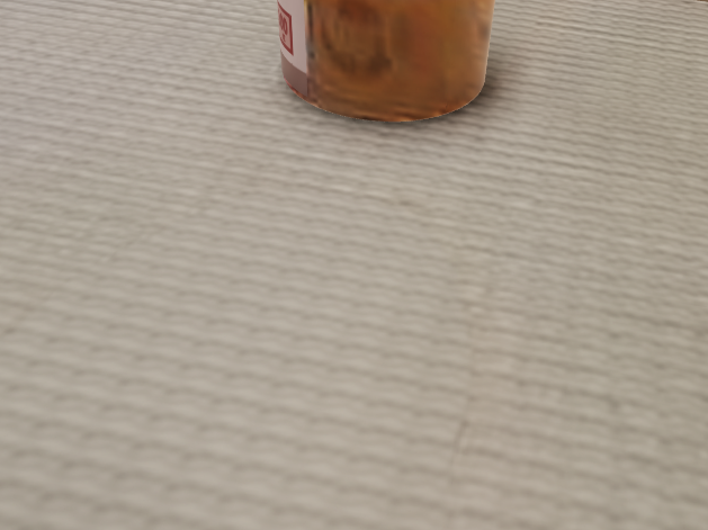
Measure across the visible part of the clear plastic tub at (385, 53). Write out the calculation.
Physical span ≈ 7.7 cm
Opposite edges: (279, 26), (490, 38)
Span in pixels = √((490 - 279)² + (38 - 26)²) = 211 px
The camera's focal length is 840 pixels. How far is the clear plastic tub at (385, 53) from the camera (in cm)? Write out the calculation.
Depth = focal length × physical span / span in pixels = 840 × 7.7 / 211 = 30.7 cm
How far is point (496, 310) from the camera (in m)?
0.226
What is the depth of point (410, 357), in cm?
20.9
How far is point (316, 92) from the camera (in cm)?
30.3
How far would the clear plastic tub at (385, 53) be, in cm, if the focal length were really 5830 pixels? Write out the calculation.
Depth = focal length × physical span / span in pixels = 5830 × 7.7 / 211 = 212.8 cm
